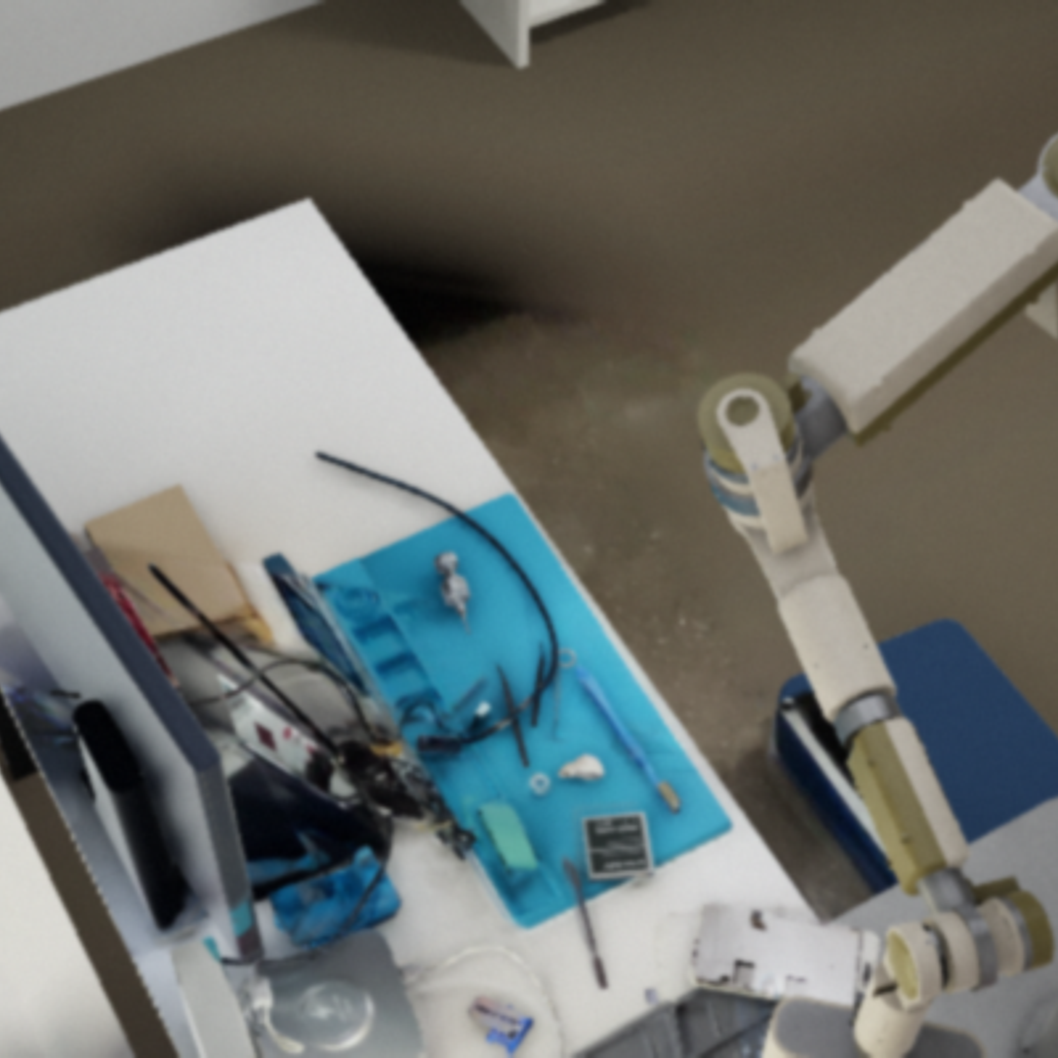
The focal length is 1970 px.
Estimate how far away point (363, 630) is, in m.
1.868
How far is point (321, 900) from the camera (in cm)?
166.0
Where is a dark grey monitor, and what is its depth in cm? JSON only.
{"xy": [183, 810], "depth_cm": 148.1}
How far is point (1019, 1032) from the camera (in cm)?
209.5
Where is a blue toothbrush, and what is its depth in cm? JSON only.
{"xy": [588, 686], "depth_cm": 182.4}
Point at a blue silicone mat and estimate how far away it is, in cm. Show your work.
Position in the image: (503, 773)
Edges: (431, 783), (621, 657)
Apparent size = sqrt((621 - 431)**2 + (783 - 657)**2) = 228 px
Physical size ~ 22.2 cm
Distance from the camera = focal length * physical size / apparent size = 1970 * 22.2 / 228 = 191.8 cm
